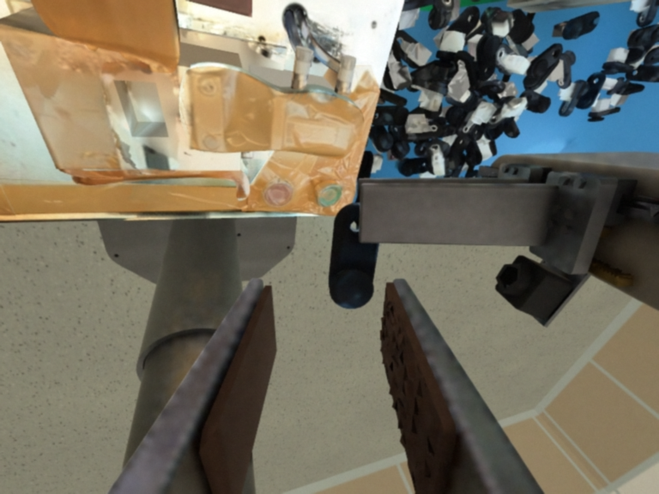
What is the depth value of pixel <371, 277>? about 15.0 centimetres
From the camera's point of view, is pixel <147, 80> more than 7.3 centimetres away? yes
hey which is further back, pixel <120, 252> or pixel <278, 106> pixel <120, 252>
